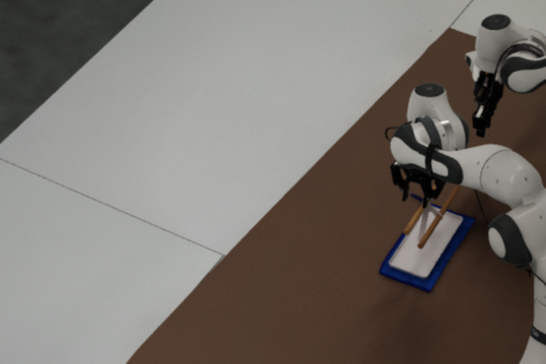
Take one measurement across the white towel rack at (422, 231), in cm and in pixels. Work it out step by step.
Physical span ≈ 26.2 cm
Opposite edges: (404, 271), (458, 185)
Apparent span = √((458 - 404)² + (271 - 185)²) = 102 px
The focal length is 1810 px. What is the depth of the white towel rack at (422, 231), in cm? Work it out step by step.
Depth = focal length × physical span / apparent span = 1810 × 26.2 / 102 = 464.9 cm
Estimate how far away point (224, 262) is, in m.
4.52
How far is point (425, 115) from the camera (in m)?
4.14
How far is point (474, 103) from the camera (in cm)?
499.1
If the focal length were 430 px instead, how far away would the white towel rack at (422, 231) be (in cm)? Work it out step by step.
Depth = focal length × physical span / apparent span = 430 × 26.2 / 102 = 110.5 cm
